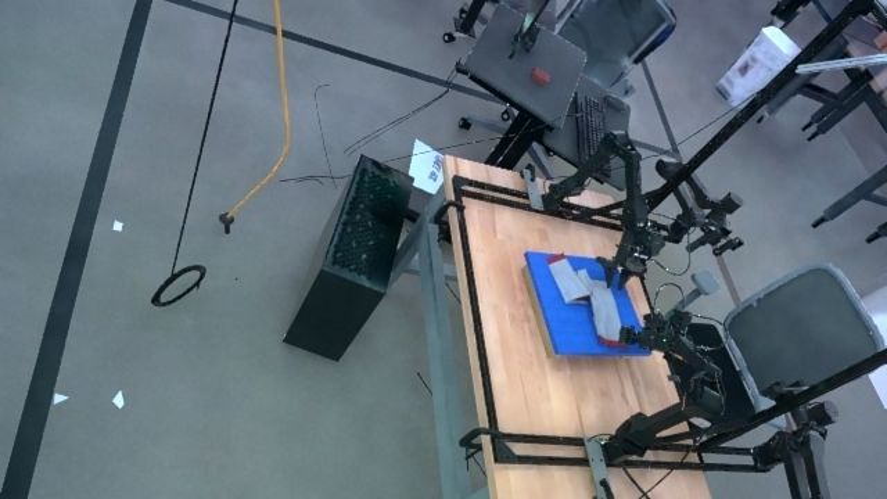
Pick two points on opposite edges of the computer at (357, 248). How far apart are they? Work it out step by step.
Real span ≈ 79.0 cm
Edge pixels: (319, 356), (388, 166)
Apparent span = √((388 − 319)² + (356 − 166)²) = 202 px
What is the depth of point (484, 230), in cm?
219.7
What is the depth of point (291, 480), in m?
2.295
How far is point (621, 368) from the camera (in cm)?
210.7
